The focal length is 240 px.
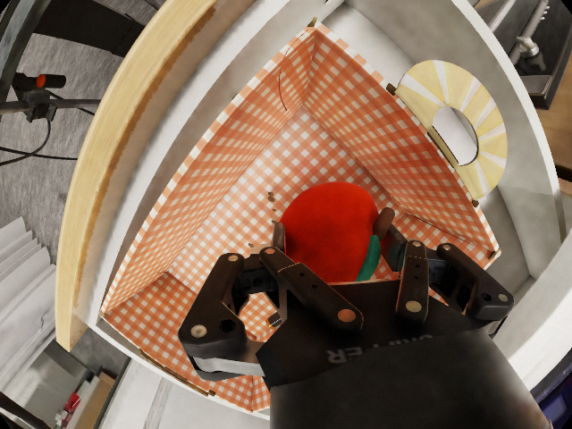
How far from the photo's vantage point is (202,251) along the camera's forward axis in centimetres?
22.2

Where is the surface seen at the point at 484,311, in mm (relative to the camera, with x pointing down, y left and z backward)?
(40, -82, -70)

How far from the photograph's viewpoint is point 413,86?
8.8 cm

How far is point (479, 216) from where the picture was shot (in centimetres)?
10.8

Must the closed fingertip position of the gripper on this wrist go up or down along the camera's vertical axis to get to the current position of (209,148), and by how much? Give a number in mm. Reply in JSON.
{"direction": "up", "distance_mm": 42}

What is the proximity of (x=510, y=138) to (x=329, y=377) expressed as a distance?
21.6 centimetres

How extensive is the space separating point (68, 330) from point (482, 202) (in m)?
0.43

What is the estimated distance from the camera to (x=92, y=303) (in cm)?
15.1

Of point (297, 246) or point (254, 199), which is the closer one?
point (297, 246)

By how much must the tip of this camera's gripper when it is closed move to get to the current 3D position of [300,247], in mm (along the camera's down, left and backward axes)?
(8, 24, 35)

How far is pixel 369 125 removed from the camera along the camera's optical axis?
0.13m

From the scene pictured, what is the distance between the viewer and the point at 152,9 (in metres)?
0.66

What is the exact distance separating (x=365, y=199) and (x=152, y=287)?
0.685 feet

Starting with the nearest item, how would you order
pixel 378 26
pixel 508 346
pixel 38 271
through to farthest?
1. pixel 508 346
2. pixel 378 26
3. pixel 38 271

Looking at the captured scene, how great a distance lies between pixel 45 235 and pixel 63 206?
415 millimetres

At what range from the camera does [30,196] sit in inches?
37.95

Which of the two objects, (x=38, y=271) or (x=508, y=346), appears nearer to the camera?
(x=508, y=346)

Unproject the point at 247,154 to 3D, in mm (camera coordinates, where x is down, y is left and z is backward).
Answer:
(-42, 27, -162)

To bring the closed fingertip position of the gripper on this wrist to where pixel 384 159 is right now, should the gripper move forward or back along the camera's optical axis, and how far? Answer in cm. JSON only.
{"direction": "back", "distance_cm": 2.3}

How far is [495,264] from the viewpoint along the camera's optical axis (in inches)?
9.57

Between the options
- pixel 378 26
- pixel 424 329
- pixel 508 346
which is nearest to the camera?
pixel 424 329

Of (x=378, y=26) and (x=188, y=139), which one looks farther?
(x=378, y=26)

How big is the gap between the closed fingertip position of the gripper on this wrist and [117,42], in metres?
0.50

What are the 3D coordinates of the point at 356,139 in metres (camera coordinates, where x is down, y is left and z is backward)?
(-0.052, -0.049, -0.157)

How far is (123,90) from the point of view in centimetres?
7.0

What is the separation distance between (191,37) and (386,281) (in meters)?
0.13

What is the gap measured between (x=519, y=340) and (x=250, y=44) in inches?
9.09
